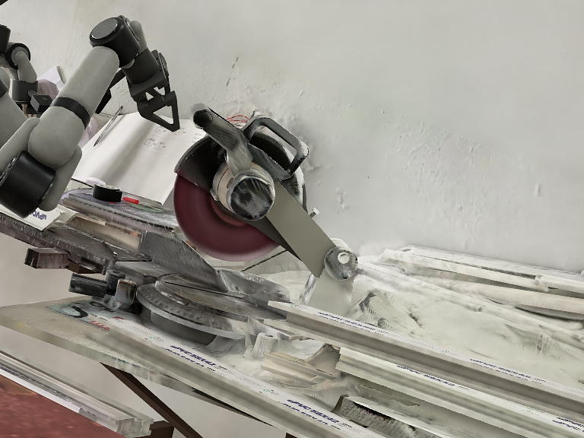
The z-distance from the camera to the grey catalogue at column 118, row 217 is 3.0 m.
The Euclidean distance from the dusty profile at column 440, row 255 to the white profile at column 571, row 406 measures 0.6 m.
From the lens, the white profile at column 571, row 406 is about 2.3 m away.
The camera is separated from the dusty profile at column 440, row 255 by 2.9 m.
